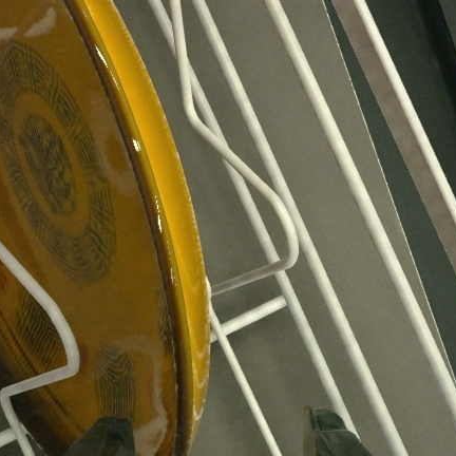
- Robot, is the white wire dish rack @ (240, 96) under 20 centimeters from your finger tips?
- Yes
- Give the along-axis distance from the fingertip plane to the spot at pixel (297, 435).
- About 6.4 centimeters along the axis.
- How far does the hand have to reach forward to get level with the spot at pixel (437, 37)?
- Still 17.6 centimeters.
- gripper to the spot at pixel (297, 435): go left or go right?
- It's right for the spot at pixel (297, 435).
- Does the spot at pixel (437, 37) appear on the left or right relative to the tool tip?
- The spot at pixel (437, 37)? right.
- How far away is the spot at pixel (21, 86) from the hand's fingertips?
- That's about 8.7 centimeters.
